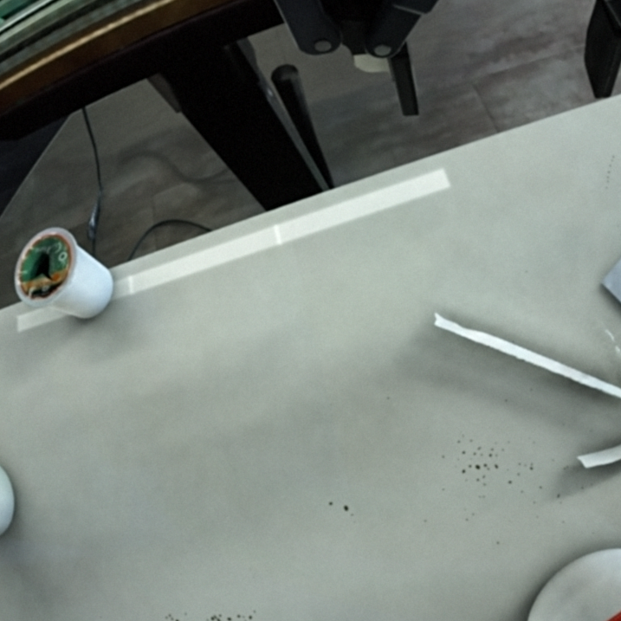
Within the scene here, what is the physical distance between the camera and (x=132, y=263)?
32.5 centimetres

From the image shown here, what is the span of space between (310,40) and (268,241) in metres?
0.161

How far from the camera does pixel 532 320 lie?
24.9 centimetres

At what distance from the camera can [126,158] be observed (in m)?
1.501

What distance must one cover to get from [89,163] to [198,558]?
5.058 ft

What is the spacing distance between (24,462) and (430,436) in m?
0.252

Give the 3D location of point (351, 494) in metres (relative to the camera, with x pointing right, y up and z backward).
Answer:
(0.020, -0.090, -0.253)

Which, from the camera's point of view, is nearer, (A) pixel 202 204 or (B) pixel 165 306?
(B) pixel 165 306

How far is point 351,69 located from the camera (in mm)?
1359

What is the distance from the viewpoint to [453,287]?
265mm

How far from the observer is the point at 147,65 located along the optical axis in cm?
49.8

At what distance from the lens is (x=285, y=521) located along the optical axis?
0.258 m

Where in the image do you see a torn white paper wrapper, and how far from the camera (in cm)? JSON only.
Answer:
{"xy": [443, 323], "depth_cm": 24.7}

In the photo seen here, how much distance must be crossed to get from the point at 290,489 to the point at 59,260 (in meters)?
0.179

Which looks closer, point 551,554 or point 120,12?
point 551,554

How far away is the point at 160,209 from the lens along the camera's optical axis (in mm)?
1409

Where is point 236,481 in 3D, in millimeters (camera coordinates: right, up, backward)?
(-38, -89, -270)

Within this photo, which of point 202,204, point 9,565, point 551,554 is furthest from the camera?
point 202,204
